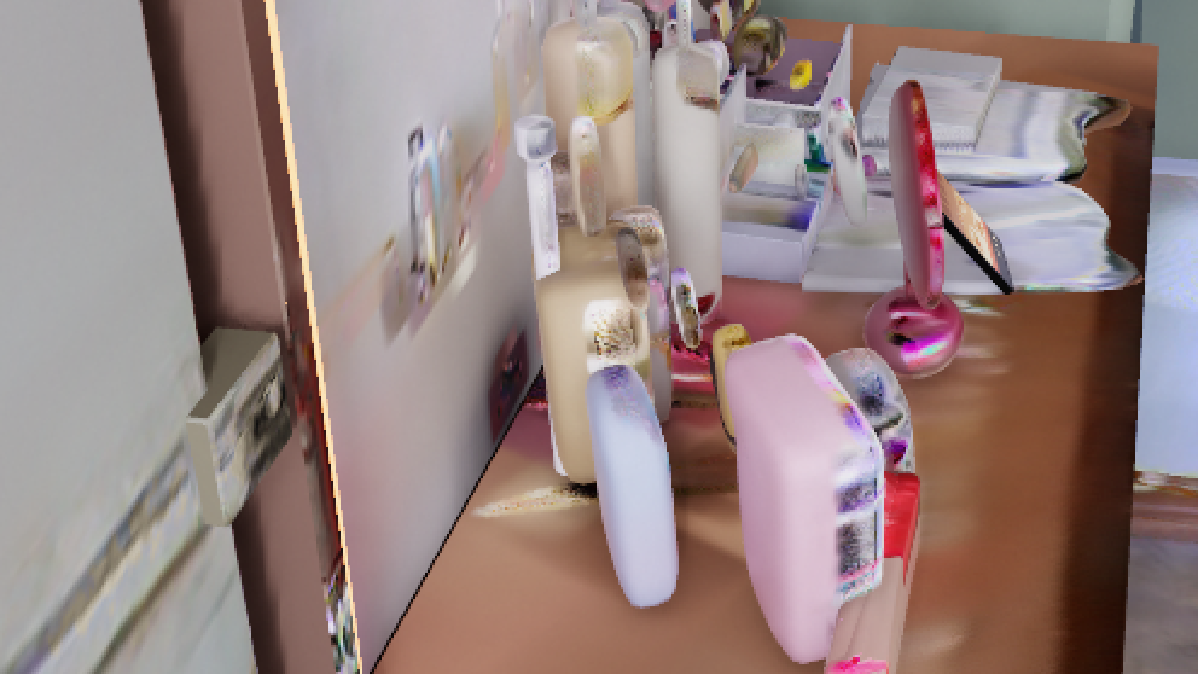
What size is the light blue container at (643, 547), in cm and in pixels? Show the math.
Actual size ≈ 18.0 cm
Opposite edges: (617, 364), (651, 605)
Size in pixels = √((651 - 617)² + (605 - 364)²) = 243 px
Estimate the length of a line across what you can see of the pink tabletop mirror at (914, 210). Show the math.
Actual size ≈ 27.0 cm
Opposite edges: (914, 79), (914, 378)
Size in pixels = 378 - 79 = 299 px
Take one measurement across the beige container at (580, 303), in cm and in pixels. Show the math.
Actual size ≈ 8.7 cm
Opposite edges: (536, 302), (649, 288)
Size in pixels = √((649 - 536)² + (302 - 288)²) = 114 px
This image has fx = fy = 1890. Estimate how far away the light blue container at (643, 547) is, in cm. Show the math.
Depth = focal length × actual size / size in pixels = 1890 × 18.0 / 243 = 140.0 cm
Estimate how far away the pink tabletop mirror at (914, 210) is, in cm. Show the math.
Depth = focal length × actual size / size in pixels = 1890 × 27.0 / 299 = 170.7 cm
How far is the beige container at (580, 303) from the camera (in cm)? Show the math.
Depth = focal length × actual size / size in pixels = 1890 × 8.7 / 114 = 144.2 cm
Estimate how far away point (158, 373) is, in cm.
91.9
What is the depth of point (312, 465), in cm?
109.7
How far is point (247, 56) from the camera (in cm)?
96.5
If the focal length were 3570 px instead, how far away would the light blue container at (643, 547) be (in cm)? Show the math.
Depth = focal length × actual size / size in pixels = 3570 × 18.0 / 243 = 264.4 cm
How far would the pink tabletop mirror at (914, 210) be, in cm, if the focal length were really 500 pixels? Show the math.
Depth = focal length × actual size / size in pixels = 500 × 27.0 / 299 = 45.2 cm
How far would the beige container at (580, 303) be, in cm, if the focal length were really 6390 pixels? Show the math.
Depth = focal length × actual size / size in pixels = 6390 × 8.7 / 114 = 487.7 cm
